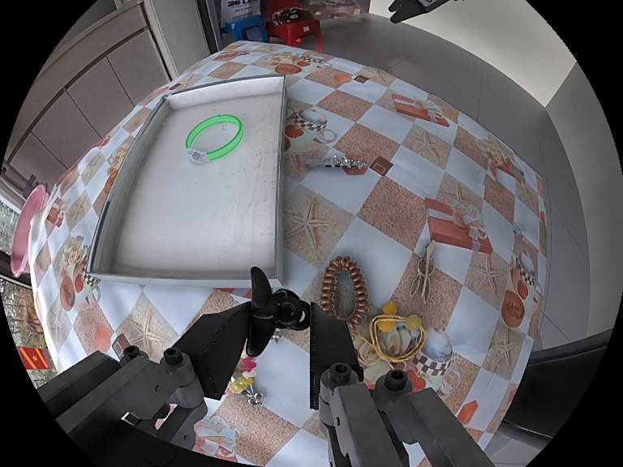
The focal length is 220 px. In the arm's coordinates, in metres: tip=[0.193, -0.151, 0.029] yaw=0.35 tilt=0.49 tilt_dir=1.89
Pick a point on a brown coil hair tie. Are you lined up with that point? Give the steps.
Brown coil hair tie: pixel (345, 263)
Spot straight below the gripper: (292, 311)
Gap right in the image ≈ 0.045 m
Gap up in the image ≈ 0.039 m
Image right, in the arm's axes = (cos(yaw), sin(yaw)) = (cos(0.35), sin(0.35)) = (0.939, 0.343)
Image up, in the arm's axes = (-sin(yaw), cos(yaw)) = (-0.343, 0.939)
Move = gap right × image right + gap up × image up = 0.045 × (0.939, 0.343) + 0.039 × (-0.343, 0.939) = (0.029, 0.052) m
Target = tip + move = (0.193, -0.151) + (0.029, 0.052) = (0.222, -0.099) m
Distance to move = √(0.029² + 0.052²) = 0.060 m
Lined up (within 0.02 m)? 0.060 ≥ 0.02, so no
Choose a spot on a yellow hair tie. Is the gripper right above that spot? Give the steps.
Yellow hair tie: pixel (388, 318)
Spot straight below the gripper: (292, 311)
Gap right in the image ≈ 0.082 m
Gap up in the image ≈ -0.009 m
Image right, in the arm's axes = (cos(yaw), sin(yaw)) = (cos(0.35), sin(0.35)) = (0.939, 0.343)
Image up, in the arm's axes = (-sin(yaw), cos(yaw)) = (-0.343, 0.939)
Move = gap right × image right + gap up × image up = 0.082 × (0.939, 0.343) + (-0.009) × (-0.343, 0.939) = (0.080, 0.020) m
Target = tip + move = (0.193, -0.151) + (0.080, 0.020) = (0.273, -0.131) m
Distance to move = √(0.080² + 0.020²) = 0.082 m
Lined up (within 0.02 m)? 0.082 ≥ 0.02, so no
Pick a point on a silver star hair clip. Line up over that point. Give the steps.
Silver star hair clip: pixel (350, 163)
Spot straight below the gripper: (292, 311)
Gap right in the image ≈ 0.061 m
Gap up in the image ≈ 0.152 m
Image right, in the arm's axes = (cos(yaw), sin(yaw)) = (cos(0.35), sin(0.35)) = (0.939, 0.343)
Image up, in the arm's axes = (-sin(yaw), cos(yaw)) = (-0.343, 0.939)
Move = gap right × image right + gap up × image up = 0.061 × (0.939, 0.343) + 0.152 × (-0.343, 0.939) = (0.005, 0.164) m
Target = tip + move = (0.193, -0.151) + (0.005, 0.164) = (0.198, 0.013) m
Distance to move = √(0.005² + 0.164²) = 0.164 m
Lined up before moving (within 0.02 m)? 0.164 ≥ 0.02, so no
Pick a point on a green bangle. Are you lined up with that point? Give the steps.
Green bangle: pixel (195, 156)
Spot straight below the gripper: (292, 311)
Gap right in the image ≈ -0.120 m
Gap up in the image ≈ 0.163 m
Image right, in the arm's axes = (cos(yaw), sin(yaw)) = (cos(0.35), sin(0.35)) = (0.939, 0.343)
Image up, in the arm's axes = (-sin(yaw), cos(yaw)) = (-0.343, 0.939)
Move = gap right × image right + gap up × image up = -0.120 × (0.939, 0.343) + 0.163 × (-0.343, 0.939) = (-0.169, 0.112) m
Target = tip + move = (0.193, -0.151) + (-0.169, 0.112) = (0.024, -0.039) m
Distance to move = √((-0.169)² + 0.112²) = 0.203 m
Lined up (within 0.02 m)? 0.203 ≥ 0.02, so no
